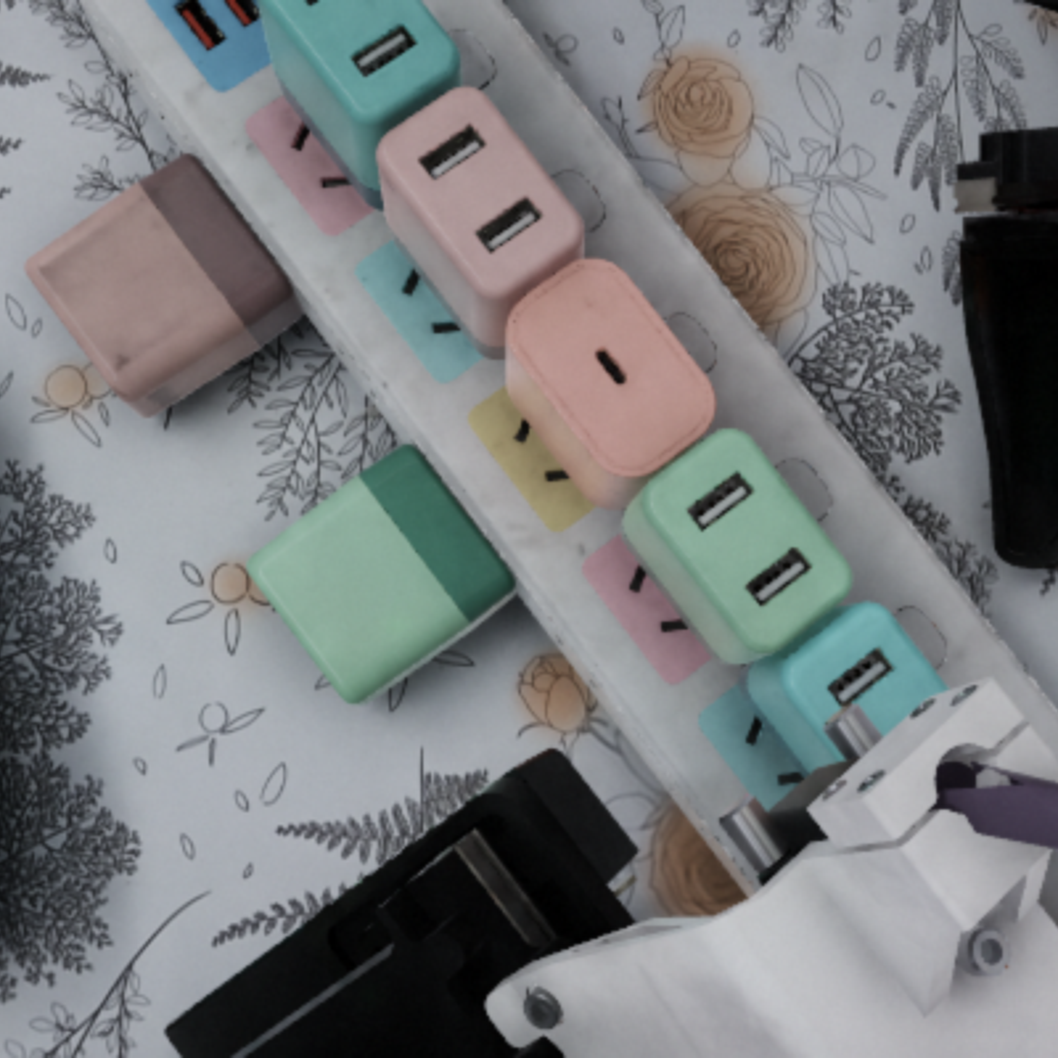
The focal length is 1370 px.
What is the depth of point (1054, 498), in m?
0.322
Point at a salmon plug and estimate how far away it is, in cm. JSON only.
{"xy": [604, 382], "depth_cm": 26.4}
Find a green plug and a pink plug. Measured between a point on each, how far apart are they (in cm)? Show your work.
Green plug: pixel (419, 554), depth ≈ 29.9 cm
Pink plug: pixel (125, 294), depth ≈ 30.2 cm
Difference in the image plane ≈ 8.7 cm
Depth difference = 30.2 - 29.9 = 0.3 cm
Distance = √(difference in the image plane² + depth difference²) = √(8.7² + 0.3²) = 8.7 cm
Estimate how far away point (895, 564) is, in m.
0.307
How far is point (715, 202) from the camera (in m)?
0.348
